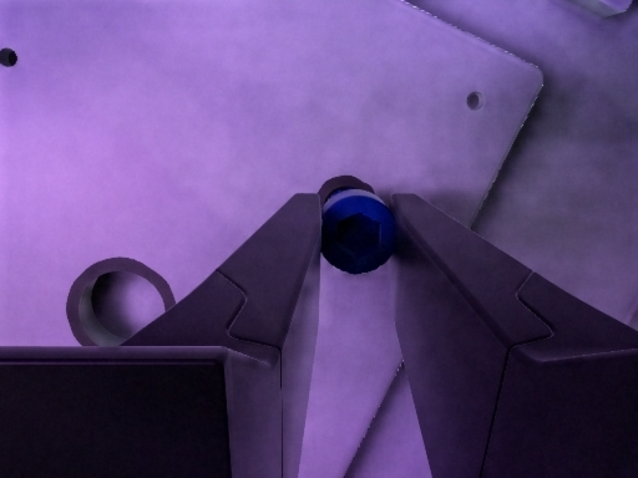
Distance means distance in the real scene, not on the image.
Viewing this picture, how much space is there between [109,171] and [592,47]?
0.10 metres

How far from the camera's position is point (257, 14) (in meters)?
0.12

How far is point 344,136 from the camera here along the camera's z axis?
0.414ft

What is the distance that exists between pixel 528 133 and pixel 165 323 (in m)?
0.10

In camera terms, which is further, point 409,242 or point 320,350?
point 320,350

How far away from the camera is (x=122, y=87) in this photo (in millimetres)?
124

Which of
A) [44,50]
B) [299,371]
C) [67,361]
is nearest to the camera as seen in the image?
[67,361]

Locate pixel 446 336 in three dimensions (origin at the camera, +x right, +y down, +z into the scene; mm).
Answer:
(15, 12, 80)

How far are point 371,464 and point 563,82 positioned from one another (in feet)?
0.30

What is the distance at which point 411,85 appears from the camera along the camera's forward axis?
12.5cm

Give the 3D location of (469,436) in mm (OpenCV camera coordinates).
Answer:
(17, 22, 74)

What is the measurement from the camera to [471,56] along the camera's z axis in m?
0.12

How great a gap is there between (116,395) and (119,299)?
107 mm

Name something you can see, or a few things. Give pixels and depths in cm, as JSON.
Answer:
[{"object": "small blue fastener", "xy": [370, 232], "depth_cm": 10.8}]

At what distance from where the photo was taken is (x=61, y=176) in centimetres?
12.6

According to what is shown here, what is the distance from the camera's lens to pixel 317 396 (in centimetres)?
13.6

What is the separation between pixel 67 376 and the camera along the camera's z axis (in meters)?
0.04

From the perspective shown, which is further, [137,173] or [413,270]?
[137,173]
